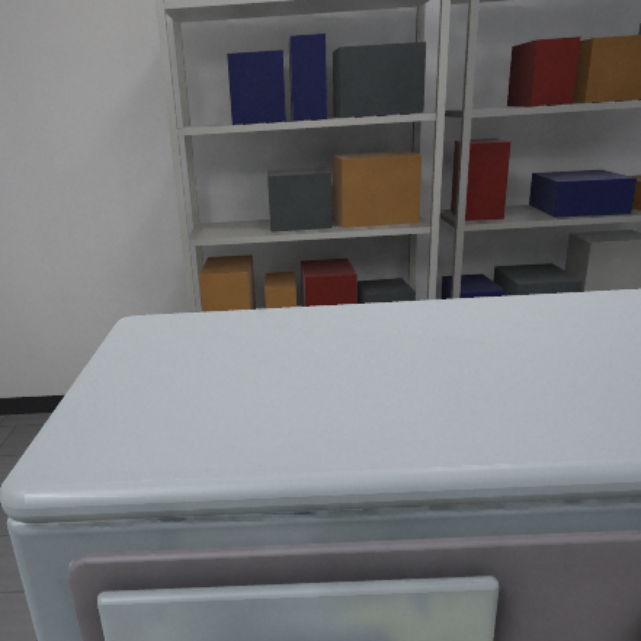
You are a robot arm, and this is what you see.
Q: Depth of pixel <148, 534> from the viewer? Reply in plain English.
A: The distance from the camera to pixel <148, 534> is 5.9 inches.
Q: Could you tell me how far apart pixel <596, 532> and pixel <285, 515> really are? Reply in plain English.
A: From pixel <596, 532> to pixel <285, 515> it is 3.0 inches.
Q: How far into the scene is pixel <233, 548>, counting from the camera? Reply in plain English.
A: The distance between the lens and pixel <233, 548> is 6.0 inches.
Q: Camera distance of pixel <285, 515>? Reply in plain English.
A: In this image, the depth of pixel <285, 515> is roughly 6.0 inches.
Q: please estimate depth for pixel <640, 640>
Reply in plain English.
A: From where the picture was taken, pixel <640, 640> is about 6.6 inches away.
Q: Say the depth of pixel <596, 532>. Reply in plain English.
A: Pixel <596, 532> has a depth from the camera of 6.2 inches.
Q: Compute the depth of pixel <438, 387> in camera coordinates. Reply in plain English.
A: Looking through the camera, pixel <438, 387> is about 7.7 inches away.
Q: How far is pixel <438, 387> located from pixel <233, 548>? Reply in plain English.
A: Between pixel <438, 387> and pixel <233, 548>, the distance is 3.2 inches.
